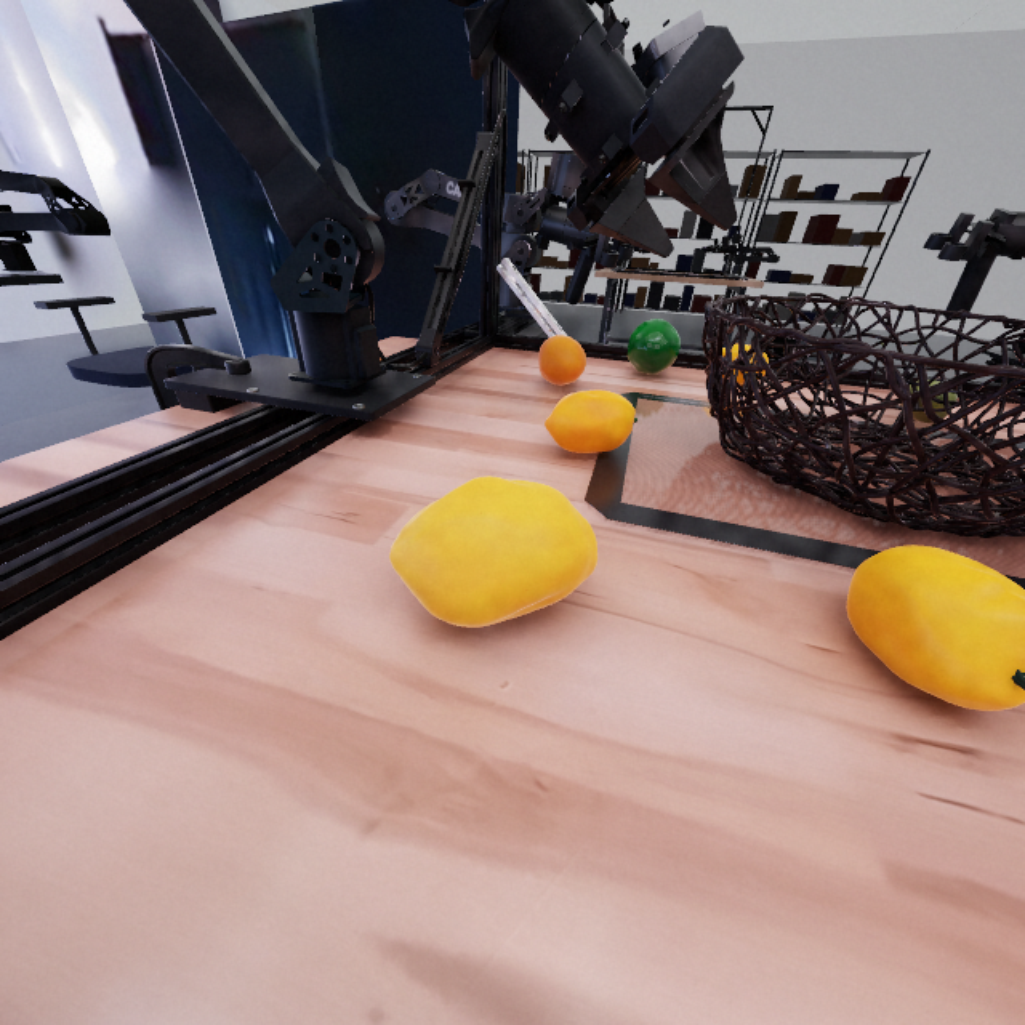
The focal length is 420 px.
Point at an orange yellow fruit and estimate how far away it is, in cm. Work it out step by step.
Pixel: (585, 412)
Opposite edges: (544, 422), (637, 422)
Size in pixels = 637 - 544 = 93 px
Physical size ≈ 7.4 cm
Depth = focal length * physical size / size in pixels = 420 * 7.4 / 93 = 33.4 cm
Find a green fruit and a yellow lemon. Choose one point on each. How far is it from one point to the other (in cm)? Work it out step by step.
Green fruit: at (649, 343), depth ≈ 54.7 cm
Yellow lemon: at (940, 594), depth ≈ 15.7 cm
Difference in the image plane ≈ 25.4 cm
Depth difference = 54.7 - 15.7 = 39.0 cm
Distance = sqrt(difference in the image plane^2 + depth difference^2) = sqrt(25.4^2 + 39.0^2) = 46.5 cm
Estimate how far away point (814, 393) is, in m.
0.435
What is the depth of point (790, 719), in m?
0.159
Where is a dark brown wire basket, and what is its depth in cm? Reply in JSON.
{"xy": [995, 516], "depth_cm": 23.3}
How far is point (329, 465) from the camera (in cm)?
31.8
